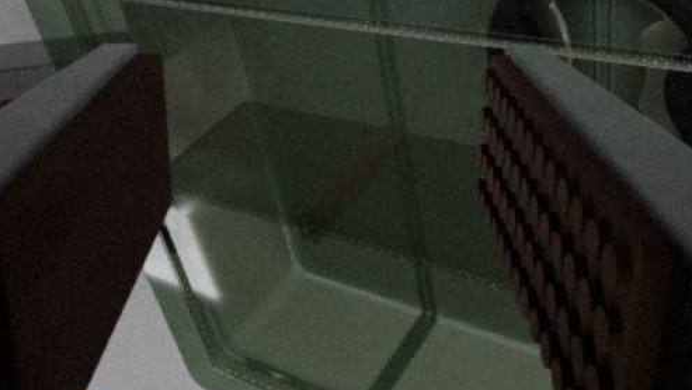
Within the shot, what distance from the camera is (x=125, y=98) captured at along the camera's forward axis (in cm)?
8.2

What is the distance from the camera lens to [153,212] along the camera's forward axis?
9.6cm

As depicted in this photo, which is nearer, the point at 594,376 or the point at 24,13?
the point at 594,376

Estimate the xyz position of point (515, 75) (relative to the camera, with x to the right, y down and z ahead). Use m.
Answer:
(0.019, -0.013, 0.091)

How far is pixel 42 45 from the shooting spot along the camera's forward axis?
0.644 ft

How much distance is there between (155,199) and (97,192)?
2.4 cm

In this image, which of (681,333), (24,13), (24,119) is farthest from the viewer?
(24,13)

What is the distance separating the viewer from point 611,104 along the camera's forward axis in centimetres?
7.7

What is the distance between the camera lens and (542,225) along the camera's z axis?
0.072 meters

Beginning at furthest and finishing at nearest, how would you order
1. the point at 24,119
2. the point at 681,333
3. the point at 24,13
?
the point at 24,13 > the point at 24,119 > the point at 681,333

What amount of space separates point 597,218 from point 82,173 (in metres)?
0.041

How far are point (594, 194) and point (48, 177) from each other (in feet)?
0.134

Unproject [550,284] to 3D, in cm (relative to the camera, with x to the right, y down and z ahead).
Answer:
(1.7, 0.7, 7.0)

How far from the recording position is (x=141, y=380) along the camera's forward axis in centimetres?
39.2

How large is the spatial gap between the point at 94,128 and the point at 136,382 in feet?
1.140

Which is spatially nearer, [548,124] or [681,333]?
[681,333]

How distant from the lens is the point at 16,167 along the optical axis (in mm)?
62

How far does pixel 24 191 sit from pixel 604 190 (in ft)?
0.137

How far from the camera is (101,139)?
74 millimetres

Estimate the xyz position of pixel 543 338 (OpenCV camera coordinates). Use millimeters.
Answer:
(17, 12, 72)

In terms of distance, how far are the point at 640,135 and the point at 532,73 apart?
22 mm

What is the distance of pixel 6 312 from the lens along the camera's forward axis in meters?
0.053
